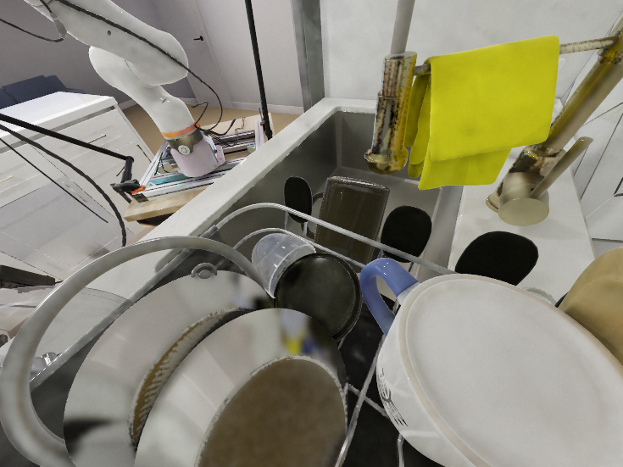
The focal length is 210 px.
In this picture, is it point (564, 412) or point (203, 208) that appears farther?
point (203, 208)

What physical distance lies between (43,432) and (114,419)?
0.048 metres

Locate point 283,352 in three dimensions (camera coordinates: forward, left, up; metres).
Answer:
(0.121, 0.017, -0.069)

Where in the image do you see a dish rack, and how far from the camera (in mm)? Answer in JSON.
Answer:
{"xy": [491, 251], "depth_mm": 150}

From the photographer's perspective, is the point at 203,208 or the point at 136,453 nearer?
the point at 136,453

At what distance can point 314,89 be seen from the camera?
0.810 m

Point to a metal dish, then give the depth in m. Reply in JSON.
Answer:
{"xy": [158, 337], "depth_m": 0.110}

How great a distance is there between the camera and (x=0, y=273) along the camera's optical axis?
13.34 inches

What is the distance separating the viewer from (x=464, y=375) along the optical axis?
90mm

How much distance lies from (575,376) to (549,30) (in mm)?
725

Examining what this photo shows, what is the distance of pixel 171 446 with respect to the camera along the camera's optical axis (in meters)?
0.096

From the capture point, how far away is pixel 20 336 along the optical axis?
0.322 feet

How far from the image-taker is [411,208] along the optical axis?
169mm

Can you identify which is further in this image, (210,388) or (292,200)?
(292,200)

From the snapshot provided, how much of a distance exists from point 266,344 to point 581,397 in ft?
0.439

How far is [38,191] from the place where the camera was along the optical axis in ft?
3.579

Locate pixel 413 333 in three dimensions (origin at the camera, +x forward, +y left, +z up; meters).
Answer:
(0.102, -0.048, -0.048)

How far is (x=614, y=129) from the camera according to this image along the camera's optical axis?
0.317 meters

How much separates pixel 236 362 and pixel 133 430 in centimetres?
5.4
